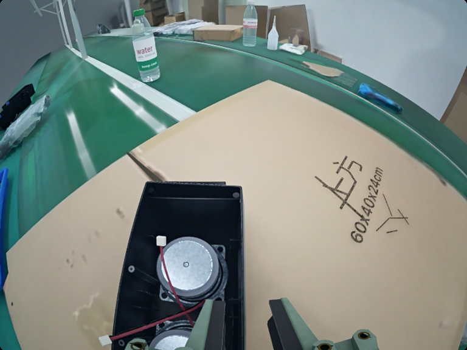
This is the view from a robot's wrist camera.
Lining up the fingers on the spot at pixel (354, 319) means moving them 119 mm right and 59 mm down.
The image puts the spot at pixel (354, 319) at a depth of 144 mm.
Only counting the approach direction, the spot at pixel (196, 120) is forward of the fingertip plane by 250 mm.
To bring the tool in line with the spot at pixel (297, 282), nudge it right.
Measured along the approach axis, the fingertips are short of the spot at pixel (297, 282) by 75 mm.
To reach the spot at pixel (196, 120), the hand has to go left.
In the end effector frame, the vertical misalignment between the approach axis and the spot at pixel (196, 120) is 216 mm up.
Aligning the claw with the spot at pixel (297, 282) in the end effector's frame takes 58 mm right and 17 mm down.
